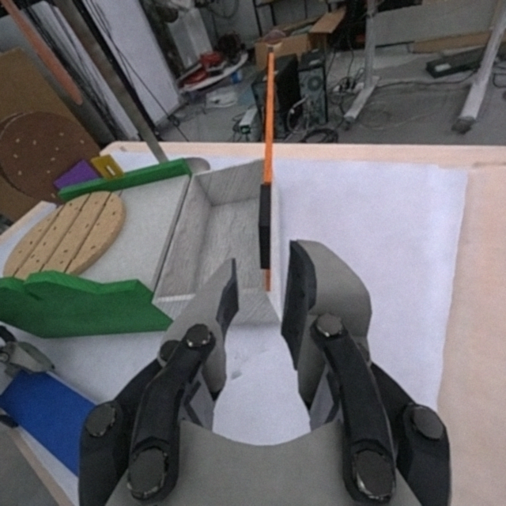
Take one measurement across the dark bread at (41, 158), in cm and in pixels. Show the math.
Physical size: about 16.6 cm
Edges: (11, 181), (82, 128)
Size in pixels = sqrt((82 - 11)^2 + (181 - 128)^2) = 89 px
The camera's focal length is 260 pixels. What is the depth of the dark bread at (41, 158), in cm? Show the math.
Depth = focal length * physical size / size in pixels = 260 * 16.6 / 89 = 48.5 cm
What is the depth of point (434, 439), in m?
0.065
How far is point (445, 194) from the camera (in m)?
0.325
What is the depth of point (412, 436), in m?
0.066
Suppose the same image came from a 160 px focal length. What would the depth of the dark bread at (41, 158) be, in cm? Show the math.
Depth = focal length * physical size / size in pixels = 160 * 16.6 / 89 = 29.8 cm
